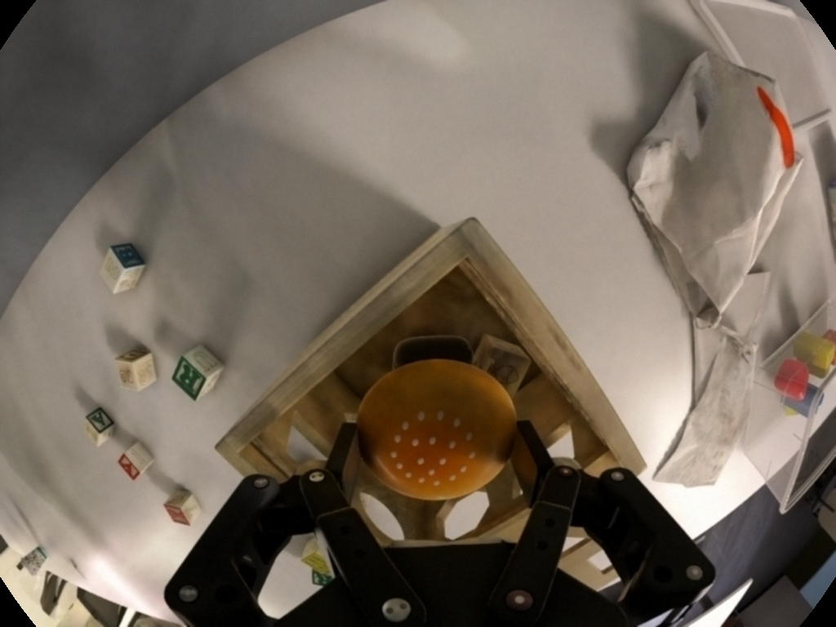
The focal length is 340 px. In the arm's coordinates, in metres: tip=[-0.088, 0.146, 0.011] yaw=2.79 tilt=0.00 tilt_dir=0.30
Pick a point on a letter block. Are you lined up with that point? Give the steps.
Letter block: pixel (123, 265)
Going straight down, the gripper lands at: (433, 393)
Offset right in the image ≈ -0.262 m
Offset up in the image ≈ 0.083 m
Image right, in the arm's axes = (cos(yaw), sin(yaw)) = (cos(2.79), sin(2.79)) = (-0.939, 0.344)
Image up, in the arm's axes = (-sin(yaw), cos(yaw)) = (-0.344, -0.939)
Move = offset right · image right + offset up · image up = -0.262 · (-0.939, 0.344) + 0.083 · (-0.344, -0.939) = (0.217, -0.168) m
Goal = tip + move = (-0.088, 0.146) + (0.217, -0.168) = (0.129, -0.022) m
Distance to move = √(0.217² + (-0.168)²) = 0.274 m
Lined up (within 0.02 m)? 0.274 ≥ 0.02, so no
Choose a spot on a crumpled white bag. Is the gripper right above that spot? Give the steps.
Crumpled white bag: pixel (708, 210)
Going straight down, the gripper lands at: (433, 393)
Offset right in the image ≈ 0.230 m
Offset up in the image ≈ 0.127 m
Image right, in the arm's axes = (cos(yaw), sin(yaw)) = (cos(2.79), sin(2.79)) = (-0.939, 0.344)
Image up, in the arm's axes = (-sin(yaw), cos(yaw)) = (-0.344, -0.939)
Move = offset right · image right + offset up · image up = 0.230 · (-0.939, 0.344) + 0.127 · (-0.344, -0.939) = (-0.260, -0.040) m
Goal = tip + move = (-0.088, 0.146) + (-0.260, -0.040) = (-0.348, 0.106) m
Distance to move = √((-0.260)² + (-0.040)²) = 0.263 m
Lined up (within 0.02 m)? 0.263 ≥ 0.02, so no
